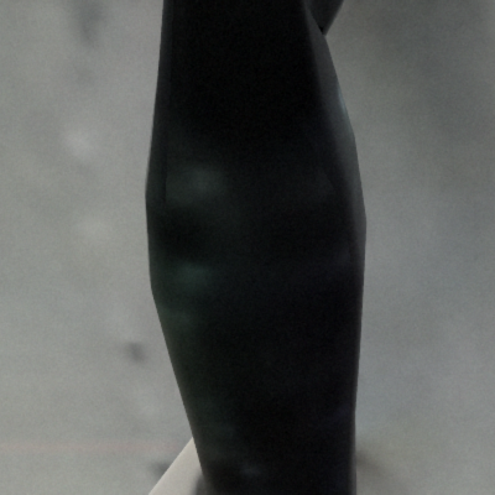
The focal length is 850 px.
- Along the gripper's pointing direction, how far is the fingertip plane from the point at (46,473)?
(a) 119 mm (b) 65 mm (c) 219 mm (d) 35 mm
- (b) 65 mm
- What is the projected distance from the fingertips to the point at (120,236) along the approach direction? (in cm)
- 0.9 cm.
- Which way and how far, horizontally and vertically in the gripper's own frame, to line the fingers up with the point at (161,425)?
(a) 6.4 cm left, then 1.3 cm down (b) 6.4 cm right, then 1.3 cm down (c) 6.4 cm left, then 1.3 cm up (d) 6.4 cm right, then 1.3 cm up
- (a) 6.4 cm left, then 1.3 cm down
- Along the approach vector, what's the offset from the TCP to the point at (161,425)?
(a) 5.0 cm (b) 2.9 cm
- (a) 5.0 cm
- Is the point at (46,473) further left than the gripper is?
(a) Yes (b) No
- (a) Yes
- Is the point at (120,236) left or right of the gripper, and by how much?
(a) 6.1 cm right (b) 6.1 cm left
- (b) 6.1 cm left
